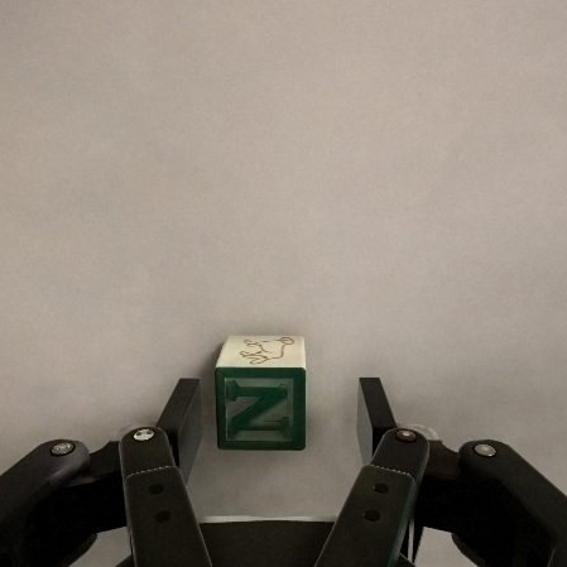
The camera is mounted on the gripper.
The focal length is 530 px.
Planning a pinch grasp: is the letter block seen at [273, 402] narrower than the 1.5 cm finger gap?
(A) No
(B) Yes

(A)

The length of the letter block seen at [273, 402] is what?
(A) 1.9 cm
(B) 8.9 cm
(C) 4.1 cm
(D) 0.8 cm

(C)

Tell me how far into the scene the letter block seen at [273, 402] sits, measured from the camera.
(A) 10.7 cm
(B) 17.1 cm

(B)

